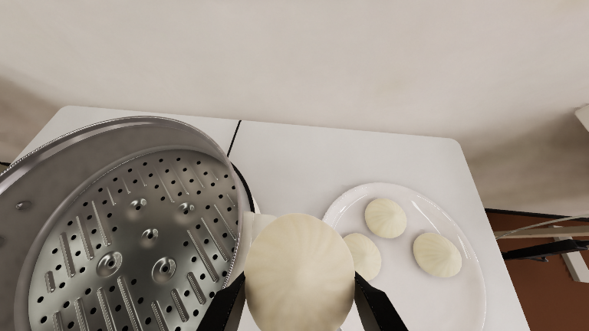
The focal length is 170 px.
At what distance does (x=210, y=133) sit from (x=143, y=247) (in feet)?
1.060

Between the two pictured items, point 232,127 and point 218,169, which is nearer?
point 218,169

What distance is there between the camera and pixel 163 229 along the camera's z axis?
0.245m

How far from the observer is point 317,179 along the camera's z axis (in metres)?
0.428

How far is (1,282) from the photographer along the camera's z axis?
19.9 cm

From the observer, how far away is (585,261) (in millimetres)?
1012

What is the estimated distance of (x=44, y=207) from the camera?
23.6 centimetres

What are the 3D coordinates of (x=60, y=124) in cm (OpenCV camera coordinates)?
(-67.7, -11.9, 49.5)

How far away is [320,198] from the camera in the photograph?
40.8 centimetres

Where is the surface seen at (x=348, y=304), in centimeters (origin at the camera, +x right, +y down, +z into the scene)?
(3.3, 8.6, 10.6)

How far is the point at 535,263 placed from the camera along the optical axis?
100.5 cm

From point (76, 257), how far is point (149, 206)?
101 mm

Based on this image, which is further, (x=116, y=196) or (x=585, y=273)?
(x=585, y=273)

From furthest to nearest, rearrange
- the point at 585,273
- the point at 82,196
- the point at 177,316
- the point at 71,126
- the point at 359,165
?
the point at 585,273
the point at 71,126
the point at 359,165
the point at 82,196
the point at 177,316

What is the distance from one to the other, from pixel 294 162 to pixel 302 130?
0.104 meters

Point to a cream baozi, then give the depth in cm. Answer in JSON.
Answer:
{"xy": [301, 267], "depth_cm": 9.7}

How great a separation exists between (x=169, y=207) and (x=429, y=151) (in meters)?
0.604

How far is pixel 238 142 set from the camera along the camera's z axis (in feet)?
1.550
